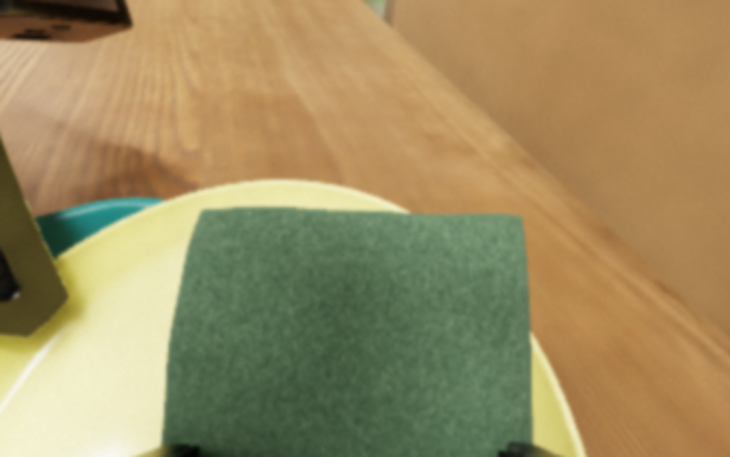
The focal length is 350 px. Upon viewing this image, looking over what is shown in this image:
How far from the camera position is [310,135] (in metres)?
0.26

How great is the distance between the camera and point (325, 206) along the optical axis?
0.15 meters

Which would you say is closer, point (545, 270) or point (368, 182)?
point (545, 270)

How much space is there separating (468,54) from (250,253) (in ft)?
1.34

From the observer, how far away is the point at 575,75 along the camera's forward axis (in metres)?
0.26

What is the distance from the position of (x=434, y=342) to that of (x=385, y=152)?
0.21m

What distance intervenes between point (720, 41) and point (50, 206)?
36.2 centimetres

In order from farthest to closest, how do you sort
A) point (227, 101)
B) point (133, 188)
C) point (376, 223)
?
point (227, 101) → point (133, 188) → point (376, 223)

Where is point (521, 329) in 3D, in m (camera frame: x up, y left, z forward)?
(-0.017, -0.027, 0.063)

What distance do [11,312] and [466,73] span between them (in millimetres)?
420

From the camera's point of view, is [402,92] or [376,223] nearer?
[376,223]

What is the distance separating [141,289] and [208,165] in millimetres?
103

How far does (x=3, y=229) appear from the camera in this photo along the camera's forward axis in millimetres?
99

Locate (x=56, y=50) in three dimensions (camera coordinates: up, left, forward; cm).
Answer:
(16.0, 27.2, 29.1)

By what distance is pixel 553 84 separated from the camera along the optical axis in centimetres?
27.8

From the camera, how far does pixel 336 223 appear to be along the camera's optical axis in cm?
6.5

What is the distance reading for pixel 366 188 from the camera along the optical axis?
0.23 metres

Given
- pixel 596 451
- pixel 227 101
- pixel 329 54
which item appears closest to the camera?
pixel 596 451

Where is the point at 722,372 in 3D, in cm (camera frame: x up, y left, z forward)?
(-6.7, -17.3, 17.9)

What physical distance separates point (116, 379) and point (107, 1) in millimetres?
130

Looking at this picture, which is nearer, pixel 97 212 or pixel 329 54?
pixel 97 212

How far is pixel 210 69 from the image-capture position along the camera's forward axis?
0.31 metres

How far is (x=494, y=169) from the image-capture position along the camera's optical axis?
266 mm
